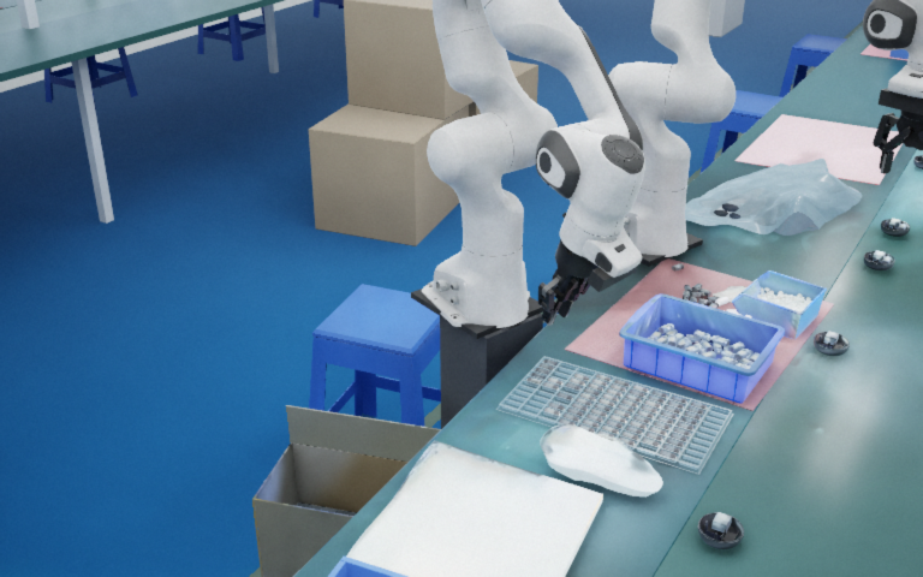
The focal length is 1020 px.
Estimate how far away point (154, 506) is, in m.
2.585
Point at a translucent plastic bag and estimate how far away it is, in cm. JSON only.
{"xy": [811, 194], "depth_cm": 225.6}
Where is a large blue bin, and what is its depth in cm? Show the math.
Position in the image: (750, 329)
Opposite edges: (626, 322), (769, 367)
Size in the image = √((769 − 626)² + (367 − 322)²) = 150 px
Physical size ≈ 25.0 cm
Depth = focal length × physical size / size in the image = 1020 × 25.0 / 150 = 170.0 cm
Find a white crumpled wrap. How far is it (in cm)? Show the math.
Position in the image: (617, 469)
Opposite edges: (539, 442), (660, 477)
Size in the image = √((660 − 539)² + (477 − 442)²) = 126 px
Physical size ≈ 18.4 cm
Depth = focal length × physical size / size in the image = 1020 × 18.4 / 126 = 149.0 cm
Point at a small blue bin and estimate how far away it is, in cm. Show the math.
Position in the image: (798, 325)
Opposite edges: (744, 290), (817, 316)
Size in the image = √((817 − 744)² + (316 − 290)²) = 77 px
Physical size ≈ 14.1 cm
Depth = focal length × physical size / size in the image = 1020 × 14.1 / 77 = 186.8 cm
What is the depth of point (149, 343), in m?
3.293
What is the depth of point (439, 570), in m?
1.304
